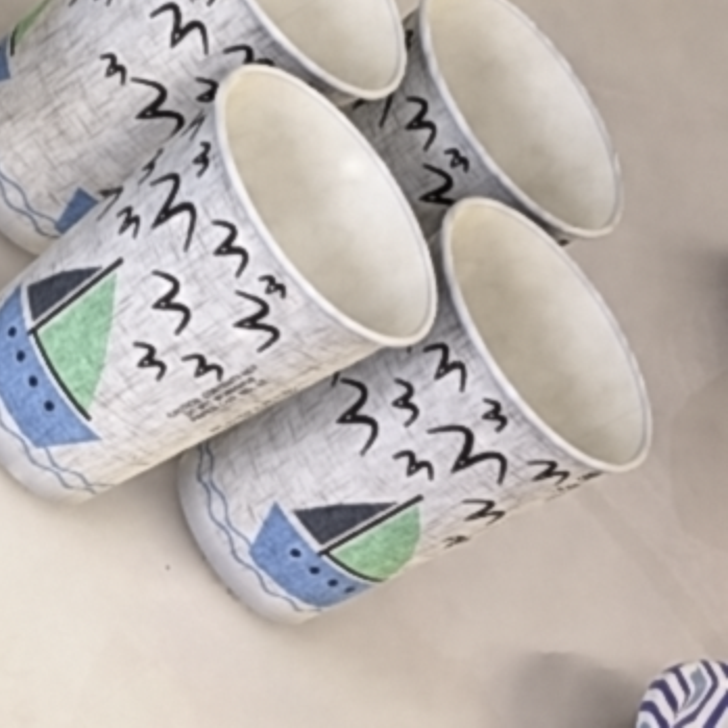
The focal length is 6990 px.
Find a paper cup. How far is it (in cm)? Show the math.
Pixel: (316, 272)
Endpoints: (29, 488), (377, 154)
Size in the image = sqrt((377 - 29)^2 + (488 - 154)^2) = 482 px
Physical size ≈ 13.3 cm
Distance from the camera = focal length * physical size / size in the image = 6990 * 13.3 / 482 = 192.9 cm
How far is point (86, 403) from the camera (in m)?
1.898
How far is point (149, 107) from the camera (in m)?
1.954
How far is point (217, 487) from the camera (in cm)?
197.2
